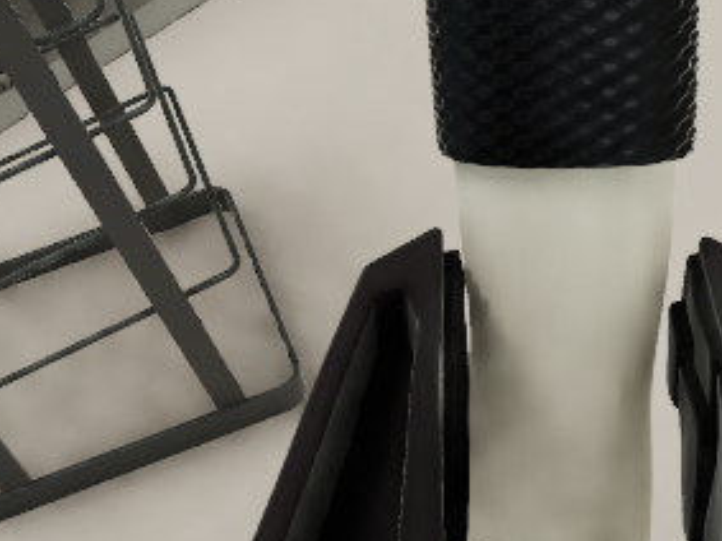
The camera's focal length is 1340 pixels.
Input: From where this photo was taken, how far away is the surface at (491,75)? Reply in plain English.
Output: The camera is 10.8 centimetres from the surface at (491,75).
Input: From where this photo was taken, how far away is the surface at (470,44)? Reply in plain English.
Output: The camera is 10.8 centimetres from the surface at (470,44).
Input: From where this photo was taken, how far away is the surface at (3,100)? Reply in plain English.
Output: The camera is 63.2 centimetres from the surface at (3,100).
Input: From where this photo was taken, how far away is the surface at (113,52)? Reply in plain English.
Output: The camera is 64.4 centimetres from the surface at (113,52).
